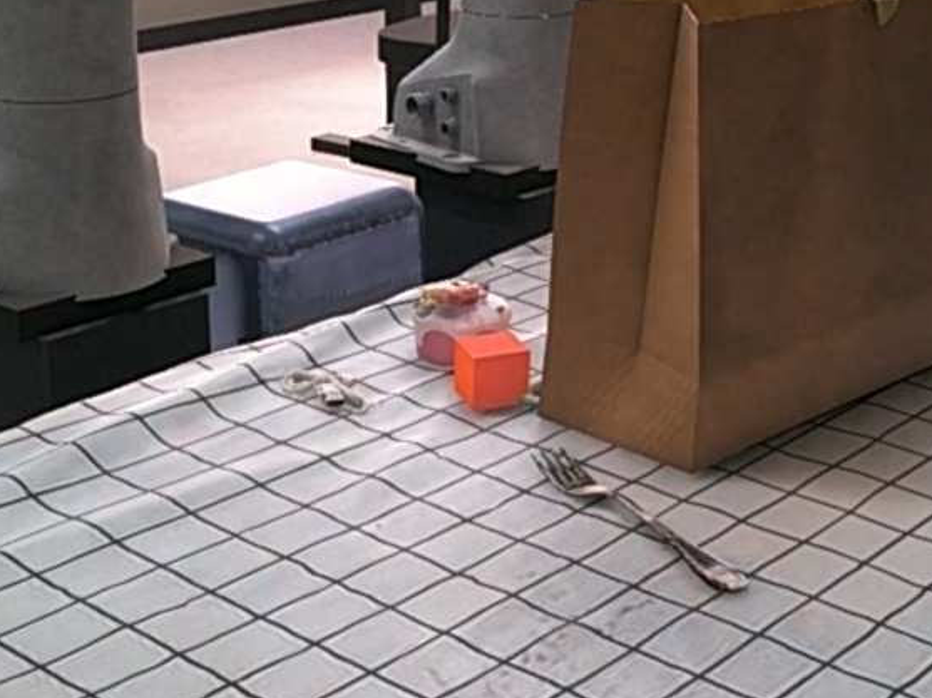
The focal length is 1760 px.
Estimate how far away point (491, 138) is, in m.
1.610
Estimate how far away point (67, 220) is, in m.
1.235
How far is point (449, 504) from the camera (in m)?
0.972
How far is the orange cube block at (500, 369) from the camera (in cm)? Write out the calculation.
True span ≈ 5.0 cm
Endpoints: (455, 376), (530, 365)
Span in the image = √((530 - 455)² + (376 - 365)²) = 76 px
Depth = focal length × true span / span in the image = 1760 × 5.0 / 76 = 115.8 cm
